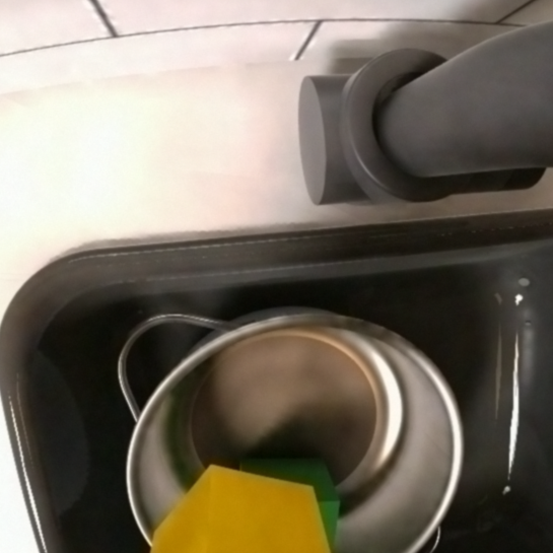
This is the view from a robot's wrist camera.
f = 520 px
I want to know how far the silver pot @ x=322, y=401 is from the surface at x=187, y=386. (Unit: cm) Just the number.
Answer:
5.9
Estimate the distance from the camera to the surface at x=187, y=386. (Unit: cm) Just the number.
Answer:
21.5
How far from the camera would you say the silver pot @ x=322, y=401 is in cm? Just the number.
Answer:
22.3
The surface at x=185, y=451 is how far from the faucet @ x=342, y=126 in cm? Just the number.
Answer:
16.6
